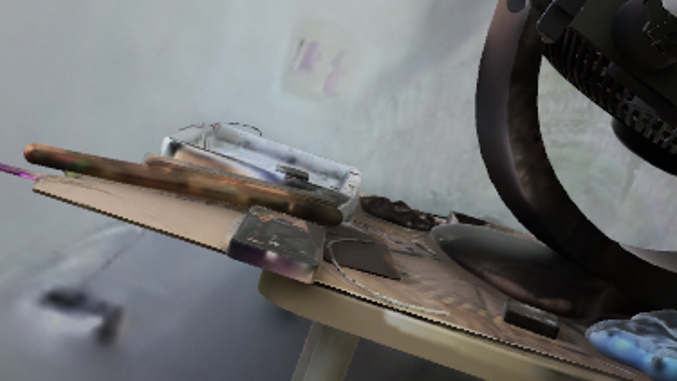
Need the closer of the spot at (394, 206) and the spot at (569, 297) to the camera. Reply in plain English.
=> Closer: the spot at (569, 297)
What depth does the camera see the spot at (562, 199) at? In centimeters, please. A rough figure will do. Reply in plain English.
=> Approximately 107 cm.
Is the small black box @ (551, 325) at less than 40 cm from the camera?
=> No
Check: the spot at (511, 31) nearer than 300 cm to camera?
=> Yes
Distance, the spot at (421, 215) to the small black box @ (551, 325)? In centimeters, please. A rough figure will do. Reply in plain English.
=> I'd say 33 cm.
